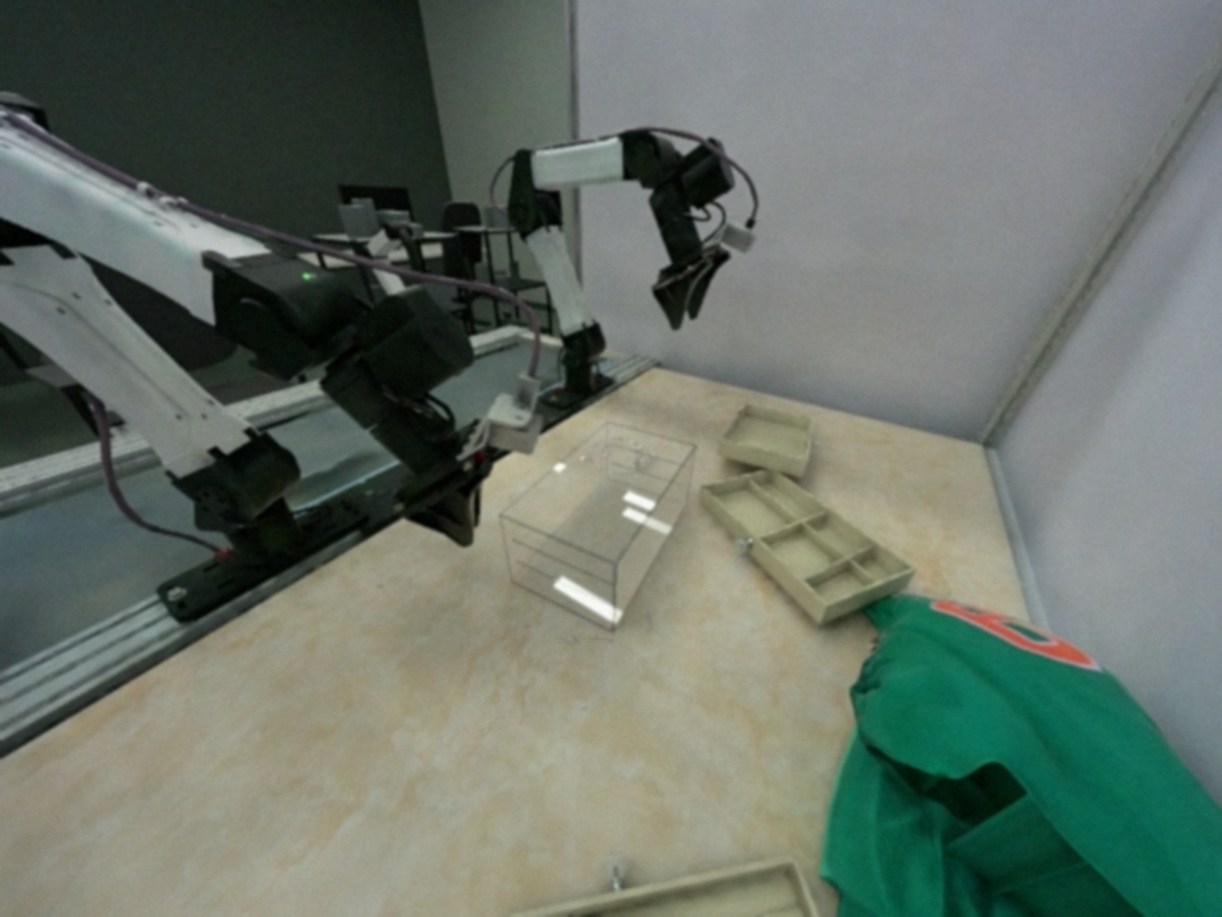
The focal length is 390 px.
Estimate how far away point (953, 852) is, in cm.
24.8
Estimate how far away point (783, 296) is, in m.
0.870
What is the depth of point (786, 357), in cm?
92.3
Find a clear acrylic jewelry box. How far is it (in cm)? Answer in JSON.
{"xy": [572, 556], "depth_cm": 37.2}
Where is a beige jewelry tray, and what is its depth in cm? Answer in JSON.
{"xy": [853, 565], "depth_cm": 44.7}
